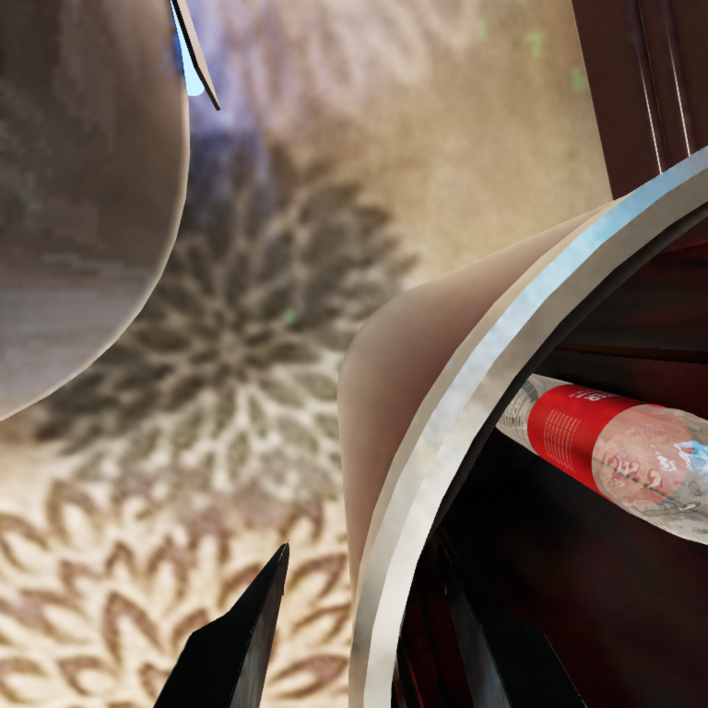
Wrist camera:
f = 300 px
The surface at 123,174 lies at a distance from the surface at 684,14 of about 38 centimetres.
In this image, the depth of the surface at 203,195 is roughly 26 centimetres.
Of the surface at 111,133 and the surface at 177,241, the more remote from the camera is the surface at 177,241.
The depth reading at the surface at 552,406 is 21 centimetres.
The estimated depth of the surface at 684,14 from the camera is 21 centimetres.
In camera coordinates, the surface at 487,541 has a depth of 24 centimetres.
